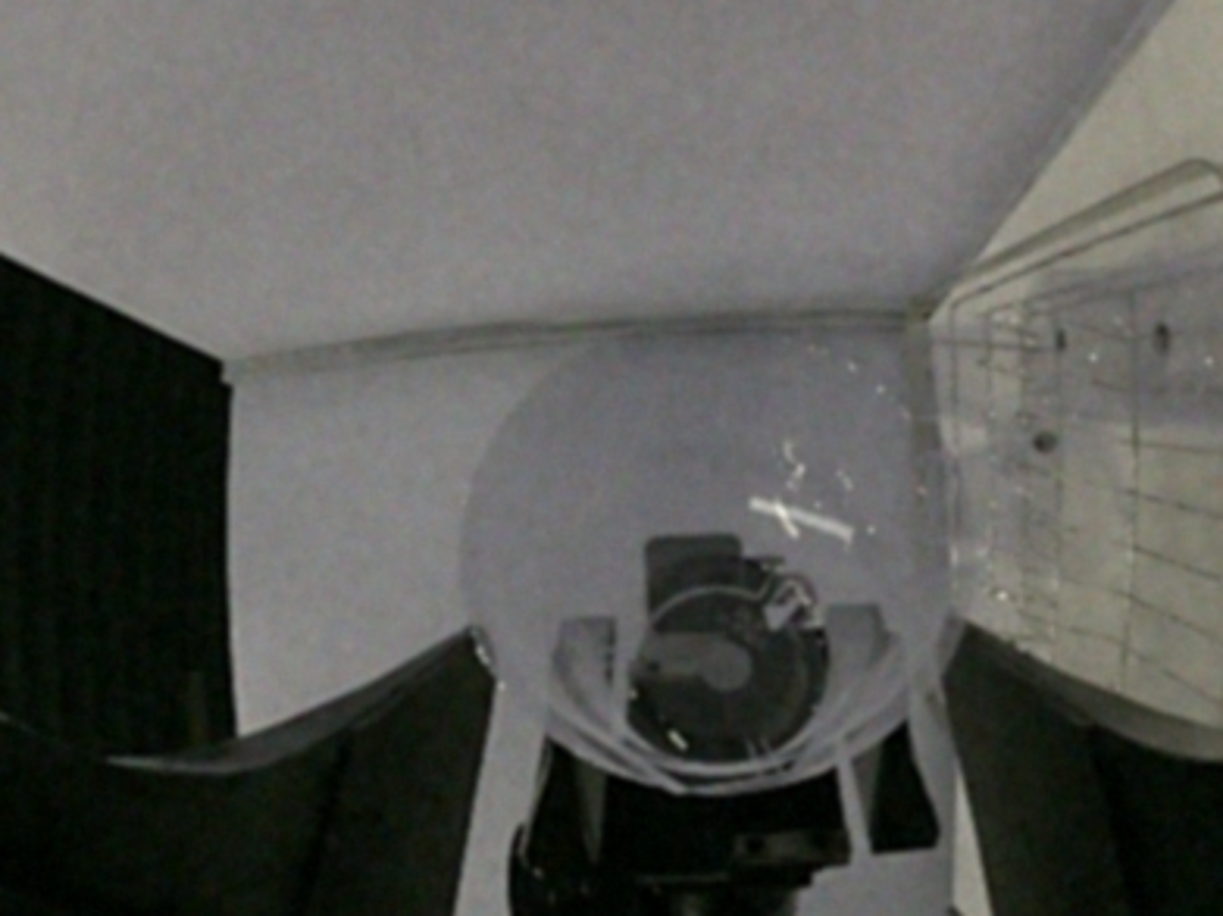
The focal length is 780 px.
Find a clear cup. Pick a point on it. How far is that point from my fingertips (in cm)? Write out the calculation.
Where the fingertips would meet: at (709, 615), depth ≈ 14.3 cm
Clear cup: at (652, 548), depth ≈ 19.2 cm
Forward = object depth − fingertip depth = 19.2 − 14.3 = 4.9 cm
Right of the fingertips ≈ -1.3 cm
Down from the fingertips ≈ -1.4 cm
Straight-line distance = √(forward² + right² + down²) = √(4.9² + (-1.3)² + (-1.4)²) = 5.3 cm
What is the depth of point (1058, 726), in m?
0.091
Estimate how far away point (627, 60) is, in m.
0.427
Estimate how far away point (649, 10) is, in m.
0.378
